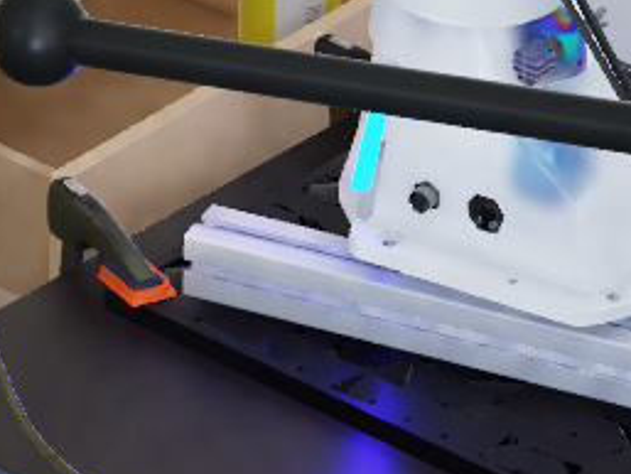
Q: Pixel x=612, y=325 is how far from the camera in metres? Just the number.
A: 2.8
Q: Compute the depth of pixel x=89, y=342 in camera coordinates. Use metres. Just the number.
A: 2.8
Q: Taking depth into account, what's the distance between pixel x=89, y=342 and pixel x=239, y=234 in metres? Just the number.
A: 0.1
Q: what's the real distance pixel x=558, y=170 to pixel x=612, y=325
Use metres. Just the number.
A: 0.1
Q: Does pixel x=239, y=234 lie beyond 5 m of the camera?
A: nope
